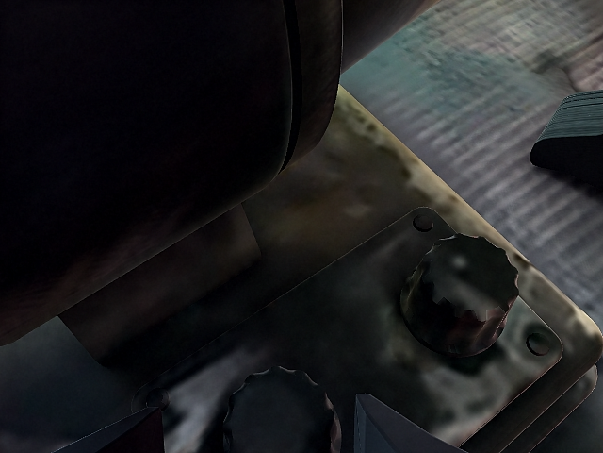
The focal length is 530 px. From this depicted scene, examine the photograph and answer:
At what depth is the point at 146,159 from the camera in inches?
2.75

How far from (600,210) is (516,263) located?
0.112 meters

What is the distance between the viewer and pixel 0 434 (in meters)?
0.143

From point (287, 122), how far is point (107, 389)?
10.3cm

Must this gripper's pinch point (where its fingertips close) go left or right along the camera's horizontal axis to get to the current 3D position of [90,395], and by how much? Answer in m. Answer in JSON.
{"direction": "left", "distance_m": 0.050}

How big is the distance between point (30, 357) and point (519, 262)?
0.489 ft

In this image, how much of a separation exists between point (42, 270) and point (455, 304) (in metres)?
0.084

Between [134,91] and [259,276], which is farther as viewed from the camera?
[259,276]

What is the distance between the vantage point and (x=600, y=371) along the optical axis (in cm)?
20.8

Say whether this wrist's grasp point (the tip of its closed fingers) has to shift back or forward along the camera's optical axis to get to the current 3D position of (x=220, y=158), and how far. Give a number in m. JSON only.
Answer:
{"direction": "back", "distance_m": 0.028}

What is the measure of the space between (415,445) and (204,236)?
0.095 metres

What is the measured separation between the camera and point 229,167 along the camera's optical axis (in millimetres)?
83

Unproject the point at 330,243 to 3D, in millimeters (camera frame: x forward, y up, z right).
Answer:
(171, -5, 9)

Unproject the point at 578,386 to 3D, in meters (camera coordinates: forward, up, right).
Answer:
(0.179, -0.054, 0.093)

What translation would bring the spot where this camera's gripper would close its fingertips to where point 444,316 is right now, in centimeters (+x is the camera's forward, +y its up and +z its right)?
(1.5, 2.0, 4.1)

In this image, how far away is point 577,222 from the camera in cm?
24.5

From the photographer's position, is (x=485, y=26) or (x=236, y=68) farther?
(x=485, y=26)

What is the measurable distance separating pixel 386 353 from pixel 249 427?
0.145 ft

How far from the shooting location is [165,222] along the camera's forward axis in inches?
3.32

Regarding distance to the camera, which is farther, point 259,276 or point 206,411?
point 259,276

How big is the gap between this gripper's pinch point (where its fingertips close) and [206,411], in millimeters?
25

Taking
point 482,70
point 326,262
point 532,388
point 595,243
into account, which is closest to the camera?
point 532,388

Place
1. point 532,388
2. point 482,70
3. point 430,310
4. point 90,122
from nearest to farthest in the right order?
point 90,122 → point 430,310 → point 532,388 → point 482,70

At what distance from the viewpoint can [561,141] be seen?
0.239 metres

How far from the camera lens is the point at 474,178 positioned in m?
0.256

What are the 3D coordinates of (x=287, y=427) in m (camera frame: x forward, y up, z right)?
(0.105, -0.040, -0.003)

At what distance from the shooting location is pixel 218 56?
6.7 centimetres
